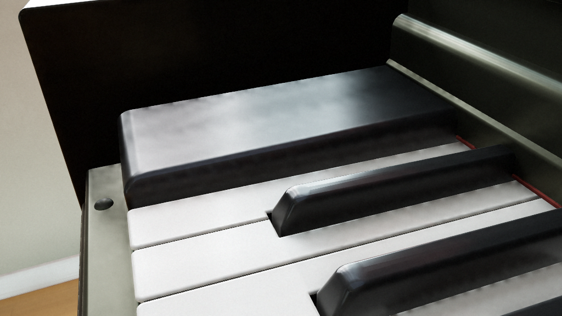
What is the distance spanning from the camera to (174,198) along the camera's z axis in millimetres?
178

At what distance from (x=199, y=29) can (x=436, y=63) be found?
11.3 centimetres

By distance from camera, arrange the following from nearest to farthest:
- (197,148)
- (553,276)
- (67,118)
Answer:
(553,276) → (197,148) → (67,118)

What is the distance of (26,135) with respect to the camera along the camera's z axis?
0.979 metres

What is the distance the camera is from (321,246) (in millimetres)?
151

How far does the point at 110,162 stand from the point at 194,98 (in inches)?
2.09

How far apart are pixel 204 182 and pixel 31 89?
2.984 feet

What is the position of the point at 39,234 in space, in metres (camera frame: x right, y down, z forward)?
(-0.576, 0.183, 1.101)

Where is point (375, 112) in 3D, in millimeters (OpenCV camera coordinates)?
(43, -20, 208)

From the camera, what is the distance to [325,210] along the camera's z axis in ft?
0.521

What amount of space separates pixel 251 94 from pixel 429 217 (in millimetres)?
110

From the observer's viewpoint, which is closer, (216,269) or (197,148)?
(216,269)

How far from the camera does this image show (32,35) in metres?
0.193

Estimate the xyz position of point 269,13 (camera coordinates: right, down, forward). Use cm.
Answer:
(-0.5, -6.9, 22.2)

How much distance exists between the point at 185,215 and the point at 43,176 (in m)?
1.002

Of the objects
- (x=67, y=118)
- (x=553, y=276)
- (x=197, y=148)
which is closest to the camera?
(x=553, y=276)

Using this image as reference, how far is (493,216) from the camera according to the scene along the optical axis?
162 mm

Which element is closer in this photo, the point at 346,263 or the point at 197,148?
the point at 346,263

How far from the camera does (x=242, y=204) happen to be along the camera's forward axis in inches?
6.75

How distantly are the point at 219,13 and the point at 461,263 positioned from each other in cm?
15.1

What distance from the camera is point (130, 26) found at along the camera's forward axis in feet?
0.670

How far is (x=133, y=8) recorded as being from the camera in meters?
0.201

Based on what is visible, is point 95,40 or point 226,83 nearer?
point 95,40
